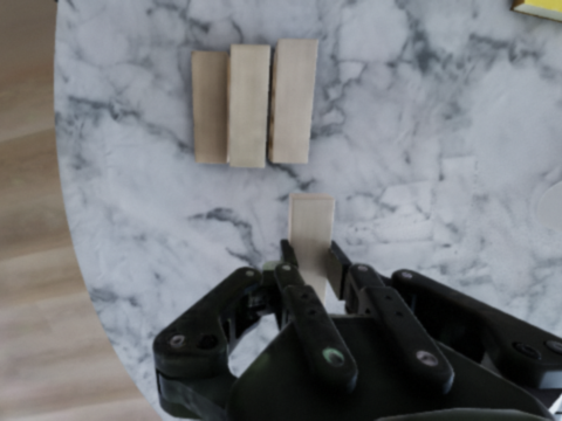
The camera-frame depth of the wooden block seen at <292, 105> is 16cm.
